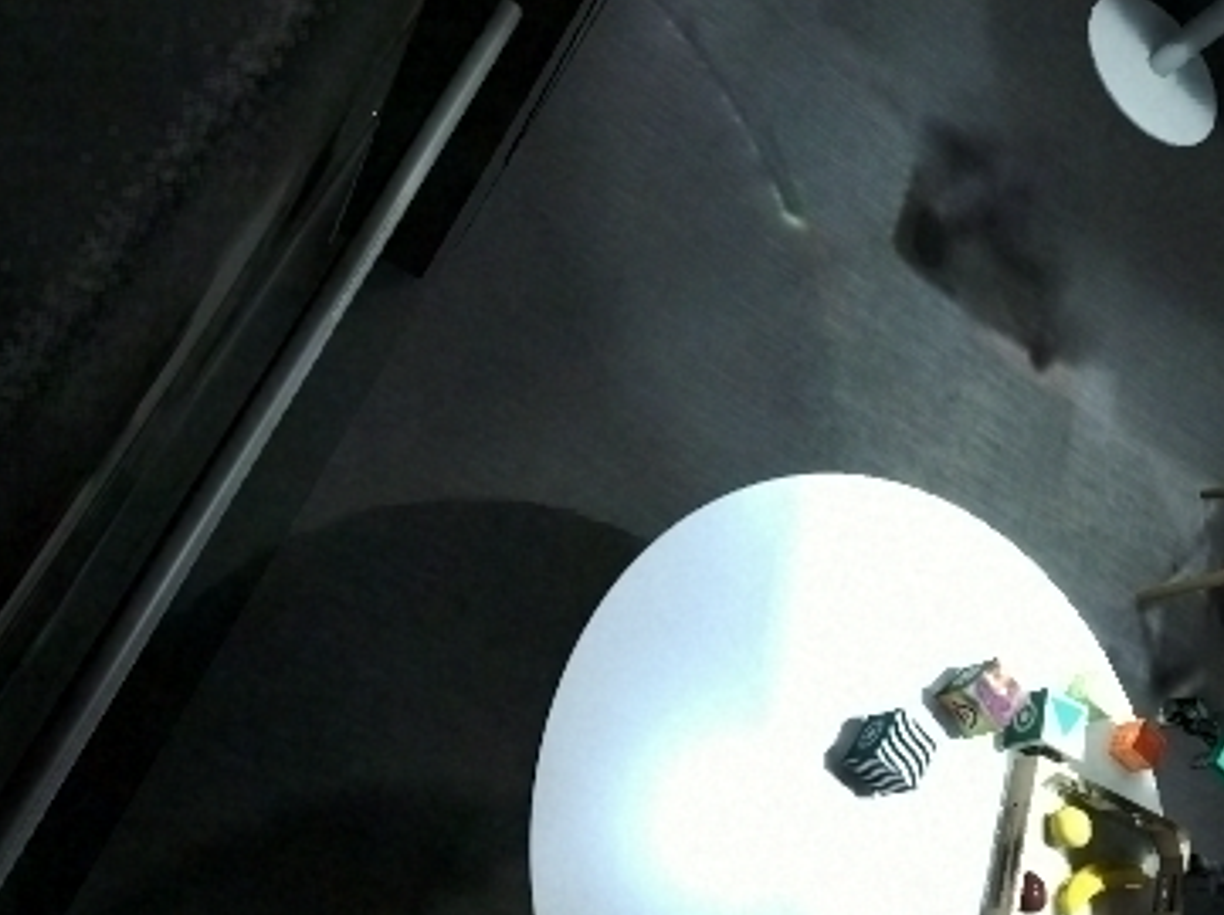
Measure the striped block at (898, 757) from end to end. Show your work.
True size ≈ 10.6 cm
Edges: (861, 725), (921, 778)
Size in pixels = √((921 − 861)² + (778 − 725)²) = 80 px
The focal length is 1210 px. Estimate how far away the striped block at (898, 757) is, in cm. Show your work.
Distance from the camera = focal length × true size / size in pixels = 1210 × 10.6 / 80 = 160.3 cm
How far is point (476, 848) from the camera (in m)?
2.04
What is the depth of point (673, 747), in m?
1.48
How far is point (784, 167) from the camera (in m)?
2.87
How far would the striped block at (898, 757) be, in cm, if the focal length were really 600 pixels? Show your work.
Distance from the camera = focal length × true size / size in pixels = 600 × 10.6 / 80 = 79.5 cm
